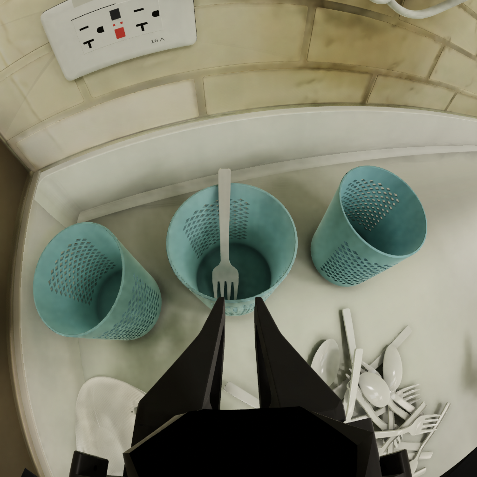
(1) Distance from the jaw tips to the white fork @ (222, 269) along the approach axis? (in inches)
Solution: 3.3 in
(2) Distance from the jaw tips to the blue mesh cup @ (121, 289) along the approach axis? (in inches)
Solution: 0.7 in
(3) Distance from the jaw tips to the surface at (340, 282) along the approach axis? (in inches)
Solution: 3.4 in
